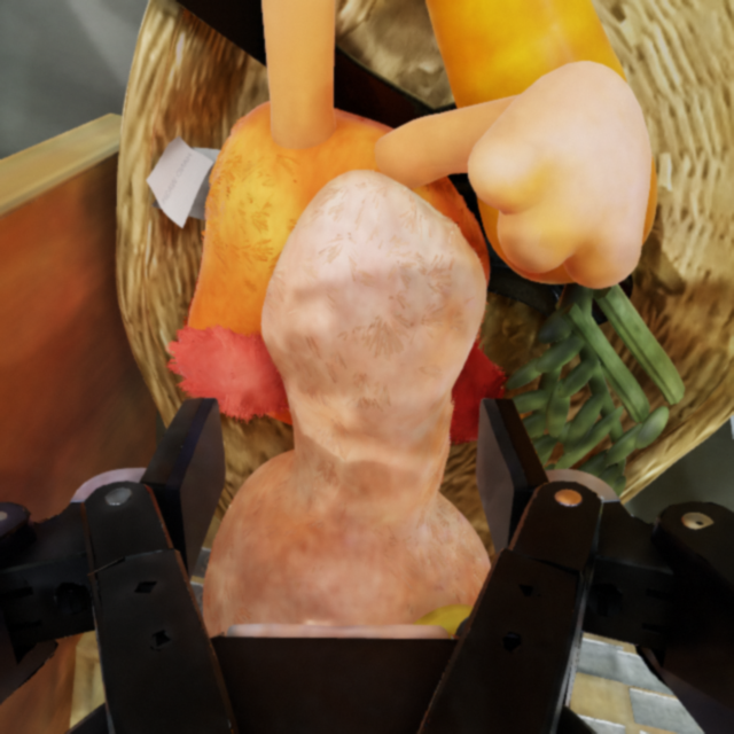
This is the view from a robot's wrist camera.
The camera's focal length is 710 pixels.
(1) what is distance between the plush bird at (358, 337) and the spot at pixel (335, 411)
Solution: 20 millimeters
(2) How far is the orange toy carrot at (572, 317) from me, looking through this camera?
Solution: 176 millimeters
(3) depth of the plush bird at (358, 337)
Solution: 153 millimeters
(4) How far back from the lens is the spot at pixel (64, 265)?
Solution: 190 millimeters
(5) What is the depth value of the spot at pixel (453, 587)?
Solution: 177 millimeters
